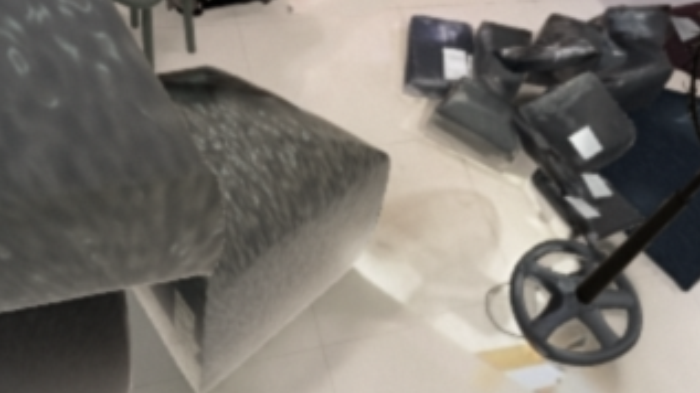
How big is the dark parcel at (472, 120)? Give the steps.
True size ≈ 26.3 cm
Edges: (439, 103), (512, 140)
Size in the image = √((512 − 439)² + (140 − 103)²) = 82 px
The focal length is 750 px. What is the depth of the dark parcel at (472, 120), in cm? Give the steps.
Distance = focal length × true size / size in the image = 750 × 26.3 / 82 = 240.5 cm
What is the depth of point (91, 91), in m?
0.972
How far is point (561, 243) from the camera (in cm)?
232.4
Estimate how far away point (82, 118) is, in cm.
94.7
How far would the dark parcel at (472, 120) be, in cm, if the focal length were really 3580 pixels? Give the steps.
Distance = focal length × true size / size in the image = 3580 × 26.3 / 82 = 1148.2 cm
